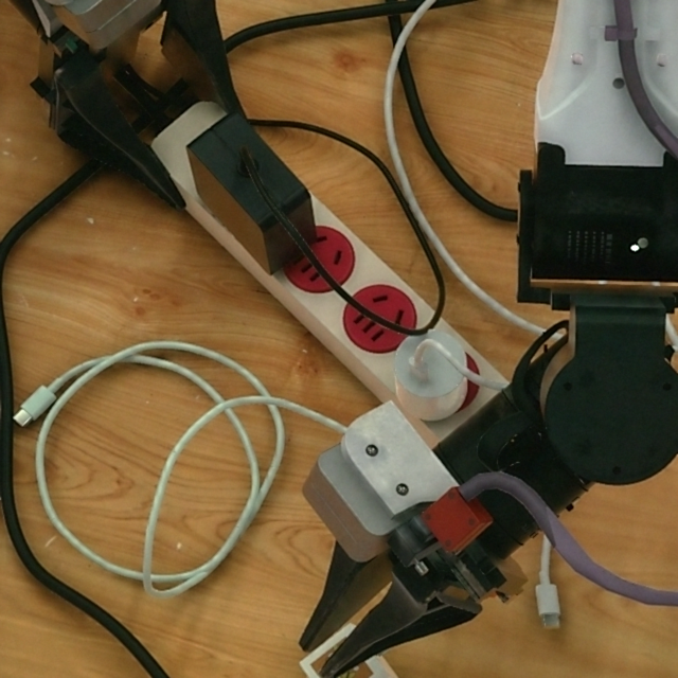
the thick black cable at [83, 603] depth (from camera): 3.9 ft
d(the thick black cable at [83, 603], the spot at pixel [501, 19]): 1.3 ft
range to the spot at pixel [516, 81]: 4.3 ft
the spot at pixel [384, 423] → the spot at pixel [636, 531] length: 0.9 ft
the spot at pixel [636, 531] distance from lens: 4.0 ft
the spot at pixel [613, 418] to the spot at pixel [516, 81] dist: 1.3 ft
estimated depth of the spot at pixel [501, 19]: 4.3 ft
